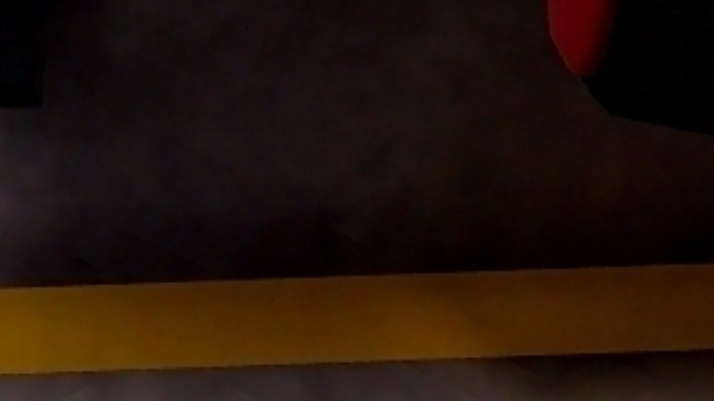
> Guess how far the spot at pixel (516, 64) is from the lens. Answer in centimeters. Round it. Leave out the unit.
90
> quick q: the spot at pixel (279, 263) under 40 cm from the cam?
No
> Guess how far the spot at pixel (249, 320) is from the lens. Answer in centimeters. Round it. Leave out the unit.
79
